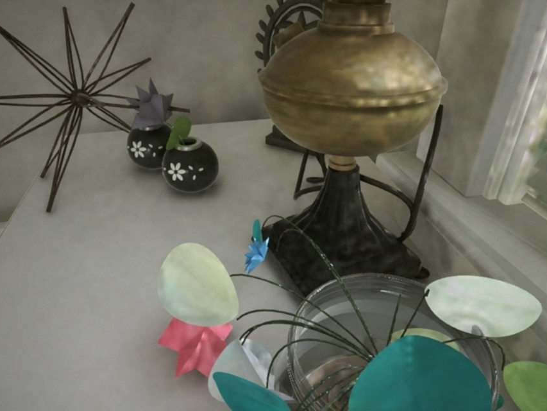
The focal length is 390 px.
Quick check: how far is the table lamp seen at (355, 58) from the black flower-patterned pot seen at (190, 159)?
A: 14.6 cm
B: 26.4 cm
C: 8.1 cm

B: 26.4 cm

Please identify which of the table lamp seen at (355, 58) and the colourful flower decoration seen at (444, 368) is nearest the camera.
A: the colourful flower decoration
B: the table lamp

A: the colourful flower decoration

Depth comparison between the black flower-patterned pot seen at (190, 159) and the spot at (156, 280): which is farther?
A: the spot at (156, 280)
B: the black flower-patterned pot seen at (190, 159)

B: the black flower-patterned pot seen at (190, 159)

